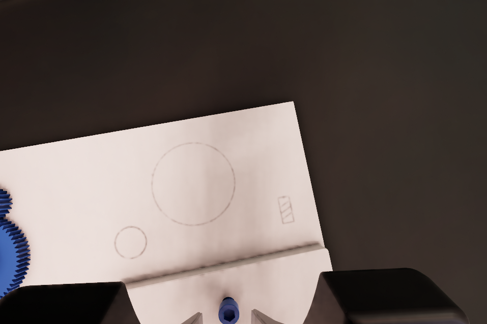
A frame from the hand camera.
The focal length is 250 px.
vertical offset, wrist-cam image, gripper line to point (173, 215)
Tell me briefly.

The gripper's vertical error to point (173, 215), expressed in its own frame, is 2.8 cm up.

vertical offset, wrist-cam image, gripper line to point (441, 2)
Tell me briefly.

The gripper's vertical error to point (441, 2), expressed in its own frame, is 18.6 cm up.

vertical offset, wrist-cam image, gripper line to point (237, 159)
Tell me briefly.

The gripper's vertical error to point (237, 159), expressed in its own frame, is 6.5 cm up.

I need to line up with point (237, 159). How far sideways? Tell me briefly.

The lateral offset of point (237, 159) from the gripper fingertips is 1.1 cm to the right.

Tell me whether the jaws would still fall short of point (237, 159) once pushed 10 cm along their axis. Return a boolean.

false

